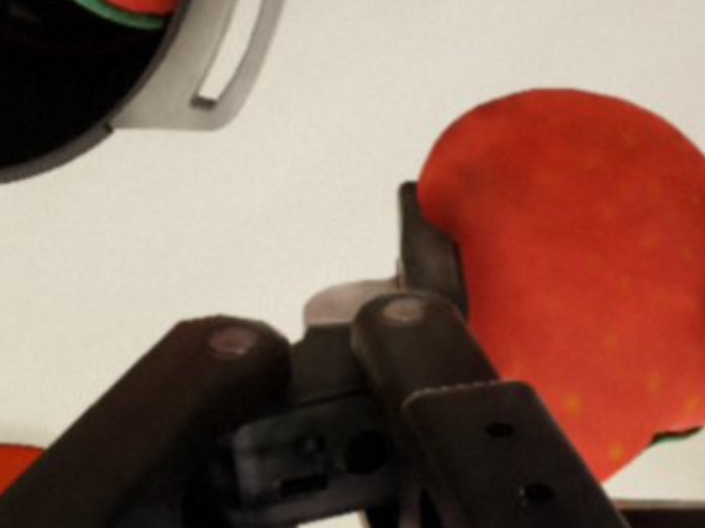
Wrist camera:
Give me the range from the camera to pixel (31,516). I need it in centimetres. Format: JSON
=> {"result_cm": 9.6}
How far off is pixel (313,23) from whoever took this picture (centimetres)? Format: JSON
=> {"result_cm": 31.8}
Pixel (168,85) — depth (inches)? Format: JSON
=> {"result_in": 9.2}
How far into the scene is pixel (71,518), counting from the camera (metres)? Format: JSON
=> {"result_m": 0.096}
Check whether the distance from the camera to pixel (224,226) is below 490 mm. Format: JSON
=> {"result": true}
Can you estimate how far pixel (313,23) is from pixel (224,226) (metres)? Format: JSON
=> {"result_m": 0.066}
